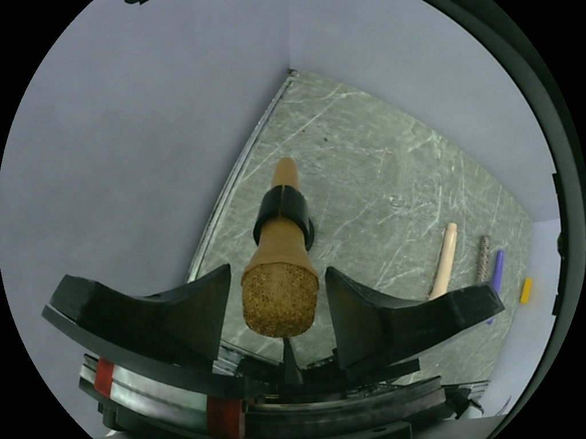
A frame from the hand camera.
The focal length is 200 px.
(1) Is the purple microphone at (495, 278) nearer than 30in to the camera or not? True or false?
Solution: true
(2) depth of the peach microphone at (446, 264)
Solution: The peach microphone at (446, 264) sits about 14.9in away.
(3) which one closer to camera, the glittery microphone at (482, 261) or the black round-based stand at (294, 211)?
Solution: I'd say the black round-based stand.
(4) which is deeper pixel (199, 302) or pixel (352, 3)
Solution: That's pixel (352, 3).
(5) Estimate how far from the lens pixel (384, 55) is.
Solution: Roughly 13.0in.
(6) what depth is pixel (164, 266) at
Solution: Approximately 12.9in.
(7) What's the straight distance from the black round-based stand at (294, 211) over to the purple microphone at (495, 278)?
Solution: Close to 27.1in.
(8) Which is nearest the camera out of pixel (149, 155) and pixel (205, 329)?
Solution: Pixel (205, 329) sits closer.
